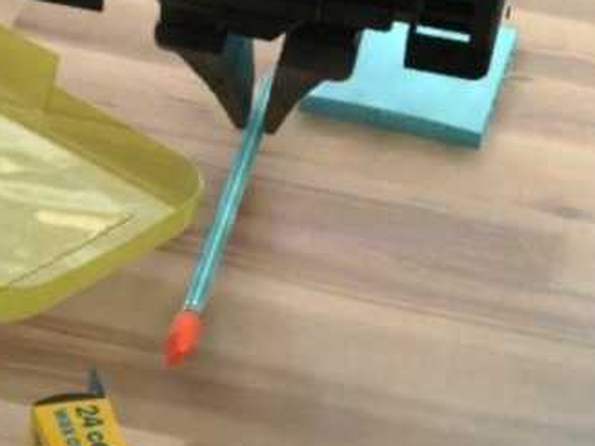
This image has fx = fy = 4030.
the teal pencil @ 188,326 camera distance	1.49 m.
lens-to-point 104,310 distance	1.53 m.
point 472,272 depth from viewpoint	1.57 m.
